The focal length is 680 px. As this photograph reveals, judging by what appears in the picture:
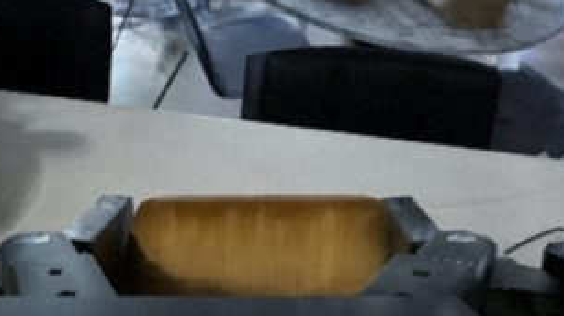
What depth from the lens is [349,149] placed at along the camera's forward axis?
1.013 metres

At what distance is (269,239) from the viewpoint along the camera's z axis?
0.150 m

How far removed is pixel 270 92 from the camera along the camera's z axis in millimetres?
1217

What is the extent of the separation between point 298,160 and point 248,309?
93.8 cm

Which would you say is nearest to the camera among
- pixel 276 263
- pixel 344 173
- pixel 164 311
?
pixel 164 311

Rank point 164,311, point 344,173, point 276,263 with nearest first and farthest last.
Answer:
point 164,311
point 276,263
point 344,173

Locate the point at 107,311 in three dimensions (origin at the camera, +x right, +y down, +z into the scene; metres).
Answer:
(-0.009, 0.008, 0.038)

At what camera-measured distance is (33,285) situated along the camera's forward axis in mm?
87

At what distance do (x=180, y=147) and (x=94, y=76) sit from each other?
1.189 feet

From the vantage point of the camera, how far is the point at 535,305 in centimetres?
11.2

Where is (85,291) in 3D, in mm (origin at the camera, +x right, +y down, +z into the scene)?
(-24, 16, 86)

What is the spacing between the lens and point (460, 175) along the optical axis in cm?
100.1

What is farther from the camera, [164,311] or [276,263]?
[276,263]

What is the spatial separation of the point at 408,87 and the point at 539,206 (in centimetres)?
34.9

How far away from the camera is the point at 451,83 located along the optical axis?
47.75 inches

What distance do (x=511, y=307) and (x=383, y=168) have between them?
2.894 feet

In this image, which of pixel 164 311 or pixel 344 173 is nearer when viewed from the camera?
pixel 164 311

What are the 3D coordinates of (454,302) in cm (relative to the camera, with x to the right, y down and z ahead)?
(1.0, 0.8, 3.9)

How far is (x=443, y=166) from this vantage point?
101.3 cm

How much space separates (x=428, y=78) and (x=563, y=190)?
317mm

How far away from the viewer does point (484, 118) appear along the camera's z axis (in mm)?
1236

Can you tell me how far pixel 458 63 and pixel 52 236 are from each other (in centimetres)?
114.3

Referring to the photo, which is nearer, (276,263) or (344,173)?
(276,263)
